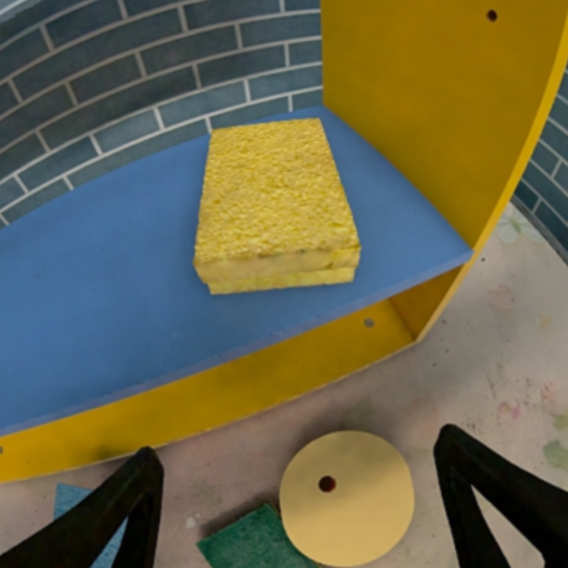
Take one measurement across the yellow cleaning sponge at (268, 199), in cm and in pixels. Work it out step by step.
Real span ≈ 7.5 cm
Opposite edges: (200, 207), (344, 191)
Apparent span = √((344 − 200)² + (207 − 191)²) = 145 px
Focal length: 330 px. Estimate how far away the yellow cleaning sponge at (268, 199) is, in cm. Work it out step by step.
Depth = focal length × real span / apparent span = 330 × 7.5 / 145 = 17.1 cm
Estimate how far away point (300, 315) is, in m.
0.160
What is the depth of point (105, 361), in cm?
15.7
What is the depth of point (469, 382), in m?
0.264
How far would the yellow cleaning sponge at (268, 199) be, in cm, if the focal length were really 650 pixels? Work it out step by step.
Depth = focal length × real span / apparent span = 650 × 7.5 / 145 = 33.6 cm
